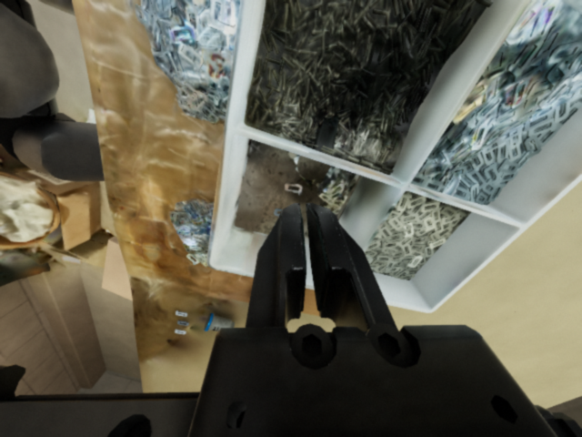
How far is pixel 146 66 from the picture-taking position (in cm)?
9.8

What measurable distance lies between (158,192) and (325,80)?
126 millimetres

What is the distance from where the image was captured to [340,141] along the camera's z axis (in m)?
0.092

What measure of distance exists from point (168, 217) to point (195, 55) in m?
0.105

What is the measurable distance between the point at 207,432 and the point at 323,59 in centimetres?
10.5

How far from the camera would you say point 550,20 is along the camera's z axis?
0.218ft

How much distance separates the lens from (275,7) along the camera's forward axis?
0.224ft

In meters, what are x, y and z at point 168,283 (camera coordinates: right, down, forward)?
(-0.116, 0.061, 0.178)

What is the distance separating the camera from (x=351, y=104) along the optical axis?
0.089m

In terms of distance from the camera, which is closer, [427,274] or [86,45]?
[86,45]

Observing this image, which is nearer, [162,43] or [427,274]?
[162,43]

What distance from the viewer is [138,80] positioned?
3.96 inches

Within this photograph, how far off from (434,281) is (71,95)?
1.504 m

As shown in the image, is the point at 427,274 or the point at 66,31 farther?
the point at 66,31

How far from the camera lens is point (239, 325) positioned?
215mm

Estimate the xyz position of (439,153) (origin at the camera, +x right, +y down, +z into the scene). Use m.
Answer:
(0.071, -0.031, 0.091)

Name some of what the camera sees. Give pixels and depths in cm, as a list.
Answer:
- wafers [484,136]: 8.9 cm
- white compartment tray [255,170]: 12.4 cm

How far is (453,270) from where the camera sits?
129 millimetres
